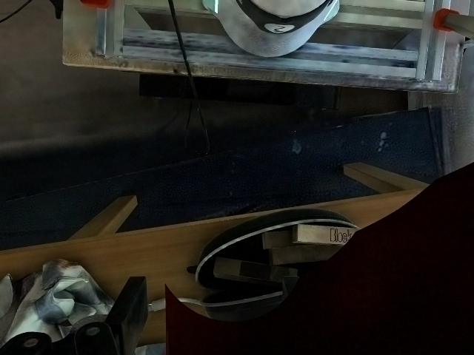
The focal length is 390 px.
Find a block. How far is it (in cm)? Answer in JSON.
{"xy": [315, 237], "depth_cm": 32.7}
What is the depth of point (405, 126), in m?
0.92
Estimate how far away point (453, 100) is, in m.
0.98
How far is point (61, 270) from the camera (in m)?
0.35
